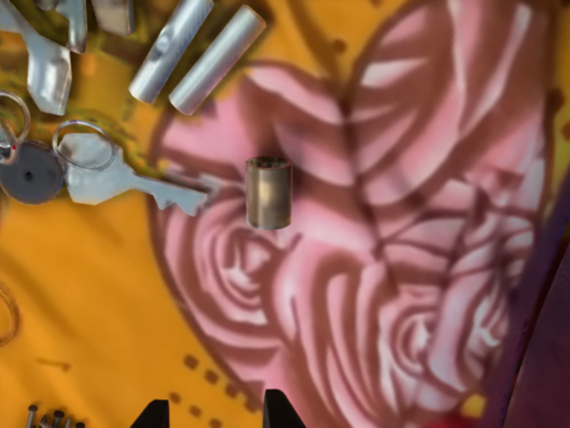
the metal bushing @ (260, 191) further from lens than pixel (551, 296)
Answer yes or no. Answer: Yes
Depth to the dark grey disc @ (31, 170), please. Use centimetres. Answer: 18.8 cm
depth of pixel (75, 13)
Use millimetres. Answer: 170 mm
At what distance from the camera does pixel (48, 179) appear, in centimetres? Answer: 19.0 cm
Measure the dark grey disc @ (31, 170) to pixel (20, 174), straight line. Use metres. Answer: 0.004 m
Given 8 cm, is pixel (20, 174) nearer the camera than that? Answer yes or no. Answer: No
